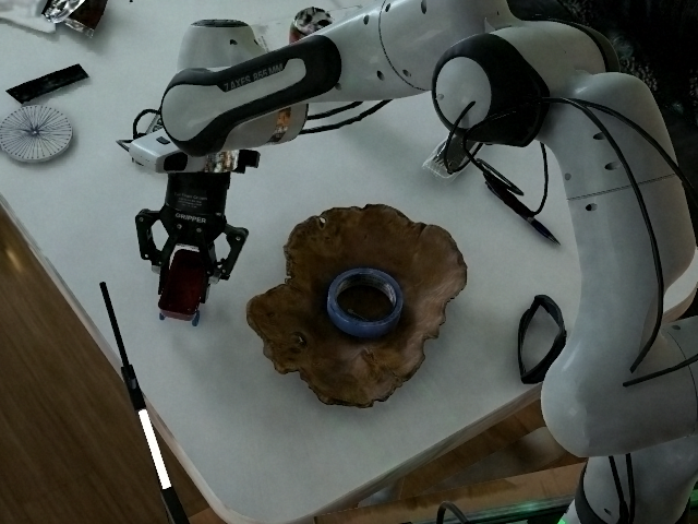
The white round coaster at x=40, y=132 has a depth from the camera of 224 cm.
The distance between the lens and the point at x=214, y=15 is 241 cm.
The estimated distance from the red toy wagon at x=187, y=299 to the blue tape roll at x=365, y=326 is 23 cm.
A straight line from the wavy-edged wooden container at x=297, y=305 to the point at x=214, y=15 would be 57 cm long.
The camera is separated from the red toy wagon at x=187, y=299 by 204 cm.
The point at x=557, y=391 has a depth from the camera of 152 cm.
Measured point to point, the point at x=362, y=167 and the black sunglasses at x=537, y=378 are 42 cm apart.
